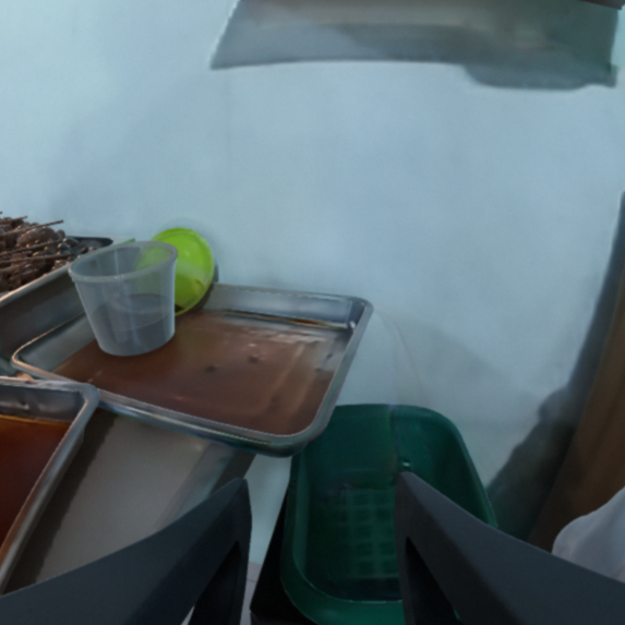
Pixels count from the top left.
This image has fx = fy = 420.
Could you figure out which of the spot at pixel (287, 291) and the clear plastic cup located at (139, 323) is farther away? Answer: the spot at pixel (287, 291)
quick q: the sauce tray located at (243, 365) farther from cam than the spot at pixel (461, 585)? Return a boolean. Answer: true
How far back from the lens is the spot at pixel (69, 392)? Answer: around 32.9 cm
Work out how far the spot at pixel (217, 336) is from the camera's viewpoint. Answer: around 50.2 cm
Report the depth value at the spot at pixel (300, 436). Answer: around 28.6 cm
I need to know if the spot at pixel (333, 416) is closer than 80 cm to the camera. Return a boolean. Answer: true
